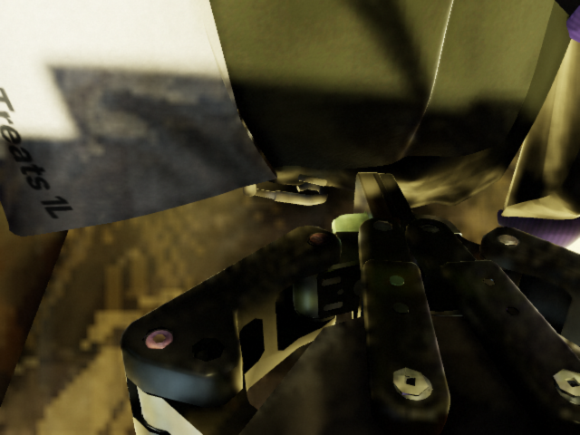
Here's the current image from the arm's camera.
To be in line with pixel <576, 75>, the fingertips should slide 64 mm right.
In camera coordinates, pixel <576, 75> has a depth of 159 mm.
Measured along the approach axis, the fingertips are short of pixel <207, 205> by 31 mm.
To face pixel <207, 205> head-on, the hand should translate 64 mm left and 18 mm down.
Relative to the jaws, the side-to-side position of pixel <568, 69> is 67 mm right.
In image space, the end effector points at pixel <568, 69> after moving up.
